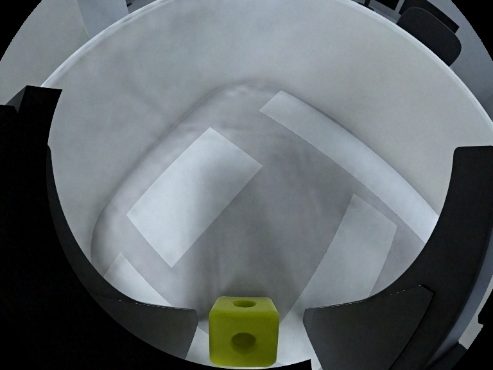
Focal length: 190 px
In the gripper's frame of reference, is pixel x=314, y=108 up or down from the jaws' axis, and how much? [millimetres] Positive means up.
142

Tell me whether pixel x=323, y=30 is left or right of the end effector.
right

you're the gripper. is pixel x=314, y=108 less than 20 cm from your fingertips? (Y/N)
Y

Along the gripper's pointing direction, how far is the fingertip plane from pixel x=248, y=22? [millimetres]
23

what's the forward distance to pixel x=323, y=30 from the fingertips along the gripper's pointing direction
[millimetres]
15

